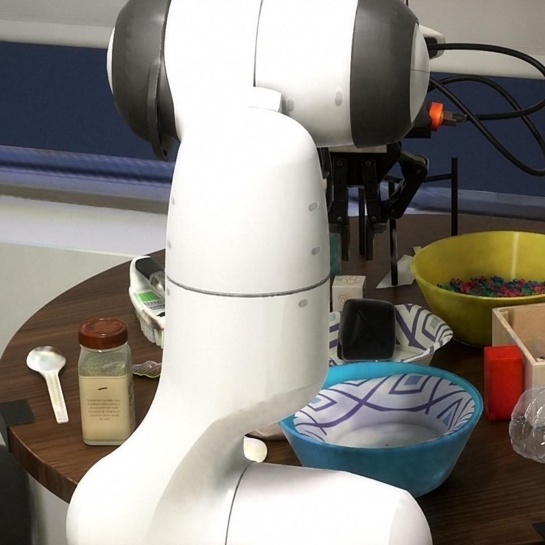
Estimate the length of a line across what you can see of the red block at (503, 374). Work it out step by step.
True size ≈ 6.5 cm
Edges: (503, 345), (503, 419)
Size in pixels = 419 − 345 = 74 px
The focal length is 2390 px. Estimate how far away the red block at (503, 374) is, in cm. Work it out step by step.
Distance from the camera = focal length × true size / size in pixels = 2390 × 6.5 / 74 = 209.9 cm
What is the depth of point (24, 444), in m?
2.123
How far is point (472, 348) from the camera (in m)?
2.271
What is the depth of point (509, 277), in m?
2.361
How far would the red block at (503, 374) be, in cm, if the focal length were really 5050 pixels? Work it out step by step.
Distance from the camera = focal length × true size / size in pixels = 5050 × 6.5 / 74 = 443.6 cm
